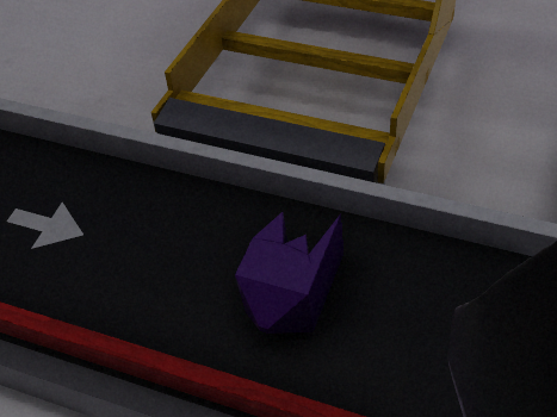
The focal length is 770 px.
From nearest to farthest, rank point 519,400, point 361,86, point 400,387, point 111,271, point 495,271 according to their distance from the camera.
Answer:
point 519,400
point 400,387
point 495,271
point 111,271
point 361,86

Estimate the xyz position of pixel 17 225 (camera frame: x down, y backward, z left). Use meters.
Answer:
(0.008, -0.362, 0.122)

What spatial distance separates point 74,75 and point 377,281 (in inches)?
9.65

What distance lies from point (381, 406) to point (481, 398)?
188 mm

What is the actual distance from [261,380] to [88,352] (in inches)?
2.71

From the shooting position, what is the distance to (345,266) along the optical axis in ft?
1.080

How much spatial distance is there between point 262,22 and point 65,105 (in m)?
0.130

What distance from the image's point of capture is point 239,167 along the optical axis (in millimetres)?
350

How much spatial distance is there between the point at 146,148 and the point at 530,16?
0.247 m

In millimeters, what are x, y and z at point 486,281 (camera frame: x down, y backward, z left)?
(30, -317, -86)

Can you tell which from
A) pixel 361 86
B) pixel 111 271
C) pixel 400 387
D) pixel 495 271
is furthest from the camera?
pixel 361 86

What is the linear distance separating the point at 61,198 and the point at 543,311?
315mm

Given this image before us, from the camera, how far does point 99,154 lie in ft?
1.259

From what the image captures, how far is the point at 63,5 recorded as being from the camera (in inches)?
20.06

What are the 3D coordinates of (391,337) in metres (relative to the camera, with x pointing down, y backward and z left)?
(0.052, -0.307, -0.045)

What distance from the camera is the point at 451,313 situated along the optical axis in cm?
31.0

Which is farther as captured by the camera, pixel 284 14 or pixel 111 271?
pixel 284 14

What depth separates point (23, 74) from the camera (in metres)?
0.472

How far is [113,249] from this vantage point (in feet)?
1.141

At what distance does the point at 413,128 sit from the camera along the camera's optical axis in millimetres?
413

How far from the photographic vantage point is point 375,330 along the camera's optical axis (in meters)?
0.310

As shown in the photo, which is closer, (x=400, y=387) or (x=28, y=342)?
(x=400, y=387)
